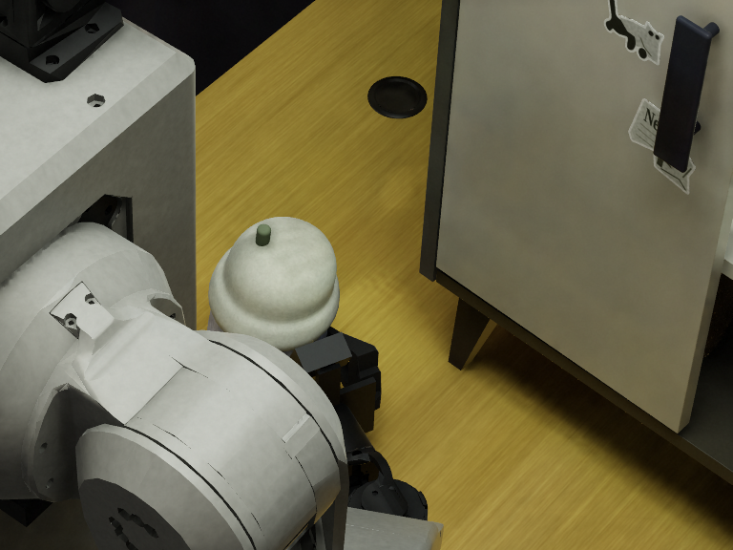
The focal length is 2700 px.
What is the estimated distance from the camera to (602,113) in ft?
6.59

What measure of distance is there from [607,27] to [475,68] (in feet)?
0.55

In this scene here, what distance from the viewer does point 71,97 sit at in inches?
55.98

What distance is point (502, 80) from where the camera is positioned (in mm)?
2072

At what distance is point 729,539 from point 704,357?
164 mm

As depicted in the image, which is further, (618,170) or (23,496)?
(618,170)

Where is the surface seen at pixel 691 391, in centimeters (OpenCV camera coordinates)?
(25.8, 9.2, 214.6)

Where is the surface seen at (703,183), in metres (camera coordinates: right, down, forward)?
(0.247, -0.067, 1.975)

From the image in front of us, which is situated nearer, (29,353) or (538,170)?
(29,353)

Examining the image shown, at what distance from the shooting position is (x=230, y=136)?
2.57 metres

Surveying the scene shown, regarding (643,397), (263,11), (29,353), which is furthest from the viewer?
(263,11)

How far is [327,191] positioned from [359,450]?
0.41m

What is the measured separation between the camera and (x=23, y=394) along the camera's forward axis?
1.39 m

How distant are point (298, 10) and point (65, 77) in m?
1.54

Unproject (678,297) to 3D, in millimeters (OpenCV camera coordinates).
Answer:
(239, 17, 2074)

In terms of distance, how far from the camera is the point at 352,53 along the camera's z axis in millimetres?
2650

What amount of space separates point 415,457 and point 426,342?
13.0cm

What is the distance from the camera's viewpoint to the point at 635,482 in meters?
2.32

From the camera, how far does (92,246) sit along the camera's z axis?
4.675 ft

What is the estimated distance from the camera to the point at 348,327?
2.42 meters

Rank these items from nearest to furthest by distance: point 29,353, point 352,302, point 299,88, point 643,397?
point 29,353
point 643,397
point 352,302
point 299,88

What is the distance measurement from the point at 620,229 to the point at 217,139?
0.60 m

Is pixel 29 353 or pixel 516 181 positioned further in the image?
pixel 516 181
